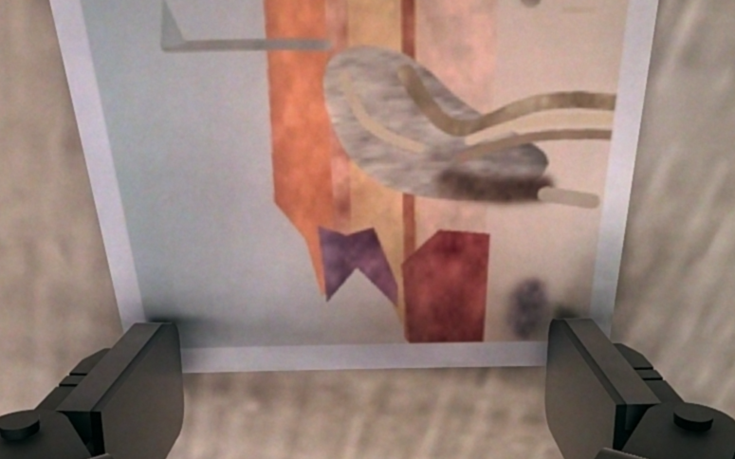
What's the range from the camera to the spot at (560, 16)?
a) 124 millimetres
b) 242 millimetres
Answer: a)
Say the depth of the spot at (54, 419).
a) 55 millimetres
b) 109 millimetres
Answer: b)
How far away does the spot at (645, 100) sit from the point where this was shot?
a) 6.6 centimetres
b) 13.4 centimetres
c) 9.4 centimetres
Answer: b)
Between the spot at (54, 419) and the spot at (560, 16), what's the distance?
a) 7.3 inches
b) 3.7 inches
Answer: b)
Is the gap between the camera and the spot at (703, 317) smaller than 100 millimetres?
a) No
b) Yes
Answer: a)
